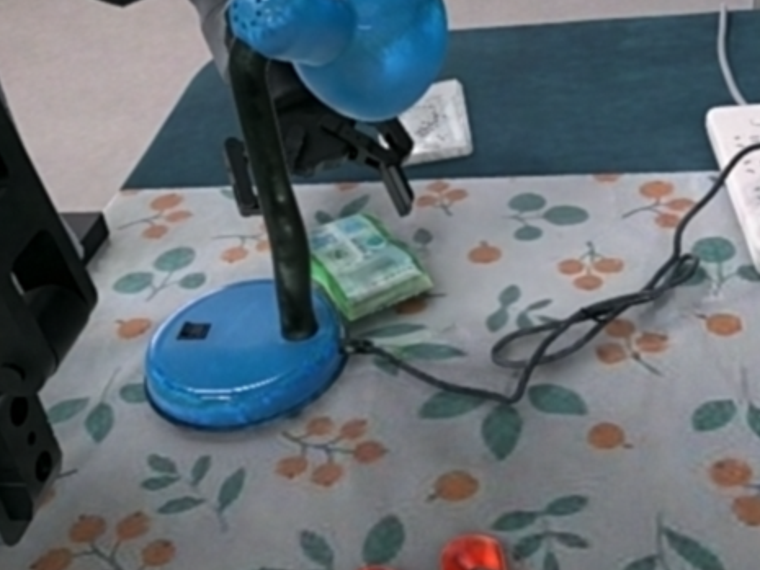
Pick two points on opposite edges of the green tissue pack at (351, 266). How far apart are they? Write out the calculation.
Real size ≈ 7.1 cm
Opposite edges: (317, 280), (402, 246)
Size in pixels = √((402 - 317)² + (280 - 246)²) = 92 px
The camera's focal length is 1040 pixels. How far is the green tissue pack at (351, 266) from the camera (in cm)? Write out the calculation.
Distance from the camera = focal length × real size / size in pixels = 1040 × 7.1 / 92 = 80.3 cm
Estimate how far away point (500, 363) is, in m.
0.719
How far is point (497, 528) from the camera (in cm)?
60.5
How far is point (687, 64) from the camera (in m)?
1.109
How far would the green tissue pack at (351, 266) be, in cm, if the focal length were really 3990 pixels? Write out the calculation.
Distance from the camera = focal length × real size / size in pixels = 3990 × 7.1 / 92 = 307.9 cm
